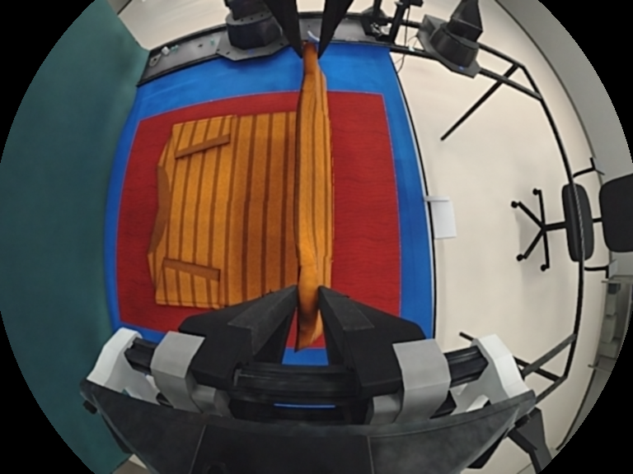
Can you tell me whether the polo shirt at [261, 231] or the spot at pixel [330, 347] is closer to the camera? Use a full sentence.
In the comparison between the polo shirt at [261, 231] and the spot at pixel [330, 347], the closer to the camera is the spot at pixel [330, 347].

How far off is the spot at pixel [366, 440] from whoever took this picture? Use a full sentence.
In this image, the depth of the spot at pixel [366, 440] is roughly 2.5 cm.

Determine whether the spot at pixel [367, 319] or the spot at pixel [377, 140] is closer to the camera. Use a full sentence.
In the comparison between the spot at pixel [367, 319] and the spot at pixel [377, 140], the closer to the camera is the spot at pixel [367, 319].

